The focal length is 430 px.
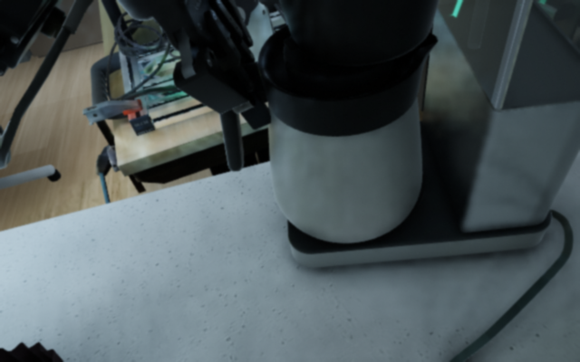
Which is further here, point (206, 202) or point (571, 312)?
point (206, 202)

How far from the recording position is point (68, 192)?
1.94m

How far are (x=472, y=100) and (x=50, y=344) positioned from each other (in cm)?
46.7

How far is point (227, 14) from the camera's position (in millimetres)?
334

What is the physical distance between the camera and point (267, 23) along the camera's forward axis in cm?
83.9

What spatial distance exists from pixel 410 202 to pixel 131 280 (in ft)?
1.03

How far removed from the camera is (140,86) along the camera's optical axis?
2.751ft

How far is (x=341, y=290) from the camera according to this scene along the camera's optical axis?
1.429 ft

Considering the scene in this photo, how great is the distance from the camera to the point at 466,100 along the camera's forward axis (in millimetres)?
356

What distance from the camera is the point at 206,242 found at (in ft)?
1.64

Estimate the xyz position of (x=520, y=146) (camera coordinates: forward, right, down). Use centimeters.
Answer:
(32.8, 17.7, -2.7)

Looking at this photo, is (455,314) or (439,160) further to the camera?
(439,160)

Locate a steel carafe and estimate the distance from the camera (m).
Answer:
[331, 148], 0.337 m

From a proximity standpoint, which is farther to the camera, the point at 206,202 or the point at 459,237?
the point at 206,202

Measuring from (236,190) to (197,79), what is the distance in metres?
0.28

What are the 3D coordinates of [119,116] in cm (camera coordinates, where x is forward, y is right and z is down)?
(86.3, -34.4, -13.1)

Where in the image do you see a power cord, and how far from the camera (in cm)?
(535,290), 36.1 cm

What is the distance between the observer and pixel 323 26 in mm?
283

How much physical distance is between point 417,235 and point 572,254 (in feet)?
0.52
